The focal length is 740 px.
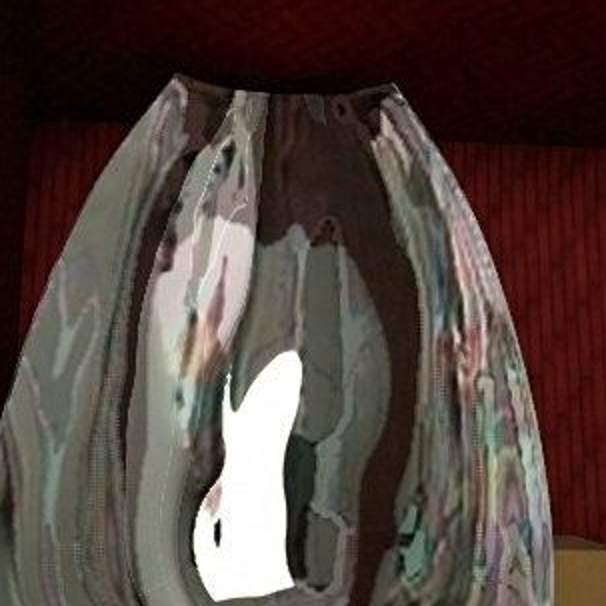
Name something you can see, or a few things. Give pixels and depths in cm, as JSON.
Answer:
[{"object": "silver metal scoop", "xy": [217, 389], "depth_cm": 18.7}]

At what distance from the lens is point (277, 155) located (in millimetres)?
207

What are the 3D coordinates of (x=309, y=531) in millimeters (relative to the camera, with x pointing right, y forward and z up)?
(1, 179, -56)

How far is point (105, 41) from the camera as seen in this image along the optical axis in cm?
20.7

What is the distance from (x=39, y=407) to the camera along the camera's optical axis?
15.2 cm

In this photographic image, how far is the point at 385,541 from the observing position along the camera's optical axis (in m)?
0.17

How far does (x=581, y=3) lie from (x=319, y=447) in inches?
5.10

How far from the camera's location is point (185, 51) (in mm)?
212

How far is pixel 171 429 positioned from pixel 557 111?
0.15 meters

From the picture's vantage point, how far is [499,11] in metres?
0.19

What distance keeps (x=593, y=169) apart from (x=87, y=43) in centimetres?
16.8

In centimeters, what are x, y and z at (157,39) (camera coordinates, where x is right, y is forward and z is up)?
(-4.1, 20.7, 7.3)

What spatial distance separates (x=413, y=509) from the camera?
172 mm

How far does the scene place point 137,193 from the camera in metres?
0.18
